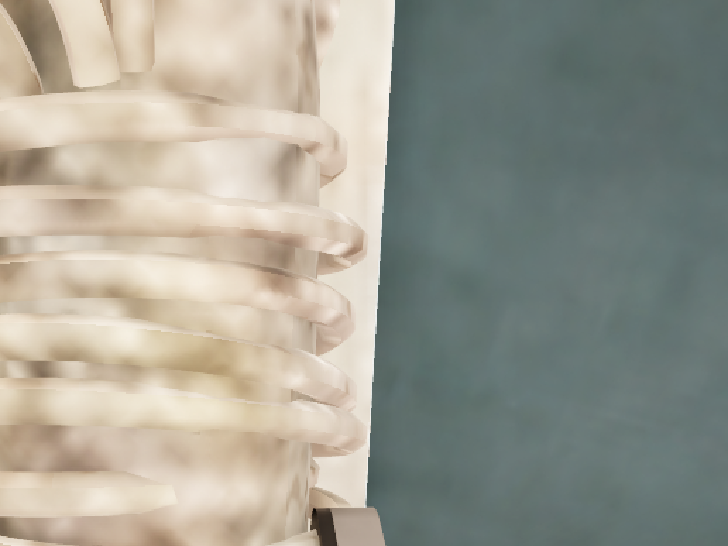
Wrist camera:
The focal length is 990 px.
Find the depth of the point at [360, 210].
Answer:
0.144m
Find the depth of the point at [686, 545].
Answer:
0.205m
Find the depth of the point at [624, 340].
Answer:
0.197m
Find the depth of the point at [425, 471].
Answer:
0.194m
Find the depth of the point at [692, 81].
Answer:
0.192m
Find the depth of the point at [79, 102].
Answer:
0.082m
